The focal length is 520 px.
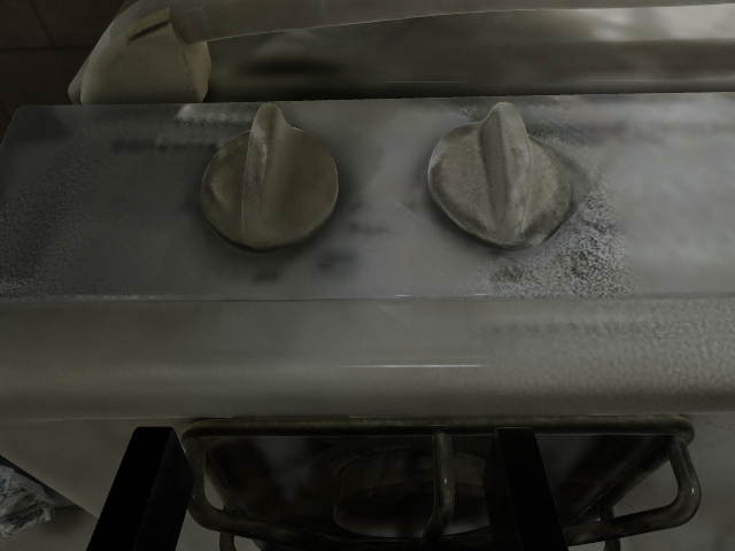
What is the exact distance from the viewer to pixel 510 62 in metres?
0.26

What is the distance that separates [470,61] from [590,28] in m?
0.08

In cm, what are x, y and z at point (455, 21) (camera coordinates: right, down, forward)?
(4.8, -13.8, 28.5)

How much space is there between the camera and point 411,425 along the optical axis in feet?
0.70

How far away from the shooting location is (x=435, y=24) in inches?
11.11

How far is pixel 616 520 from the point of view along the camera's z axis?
221mm

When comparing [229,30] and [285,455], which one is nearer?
[229,30]

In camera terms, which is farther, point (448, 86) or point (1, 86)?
point (1, 86)

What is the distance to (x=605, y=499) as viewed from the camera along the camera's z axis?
0.29 m

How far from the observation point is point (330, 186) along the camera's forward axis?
199mm

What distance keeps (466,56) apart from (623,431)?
0.19 m

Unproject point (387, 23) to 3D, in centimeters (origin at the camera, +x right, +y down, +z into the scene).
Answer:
(1.1, -13.6, 28.4)

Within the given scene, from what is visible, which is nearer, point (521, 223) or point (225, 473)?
point (521, 223)

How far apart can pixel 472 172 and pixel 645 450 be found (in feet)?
0.53

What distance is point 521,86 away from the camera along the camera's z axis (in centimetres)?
24.9

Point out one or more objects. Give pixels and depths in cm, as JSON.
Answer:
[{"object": "burner knob", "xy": [288, 172], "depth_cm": 19.6}]

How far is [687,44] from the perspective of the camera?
0.27m

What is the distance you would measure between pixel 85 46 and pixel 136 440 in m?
1.16
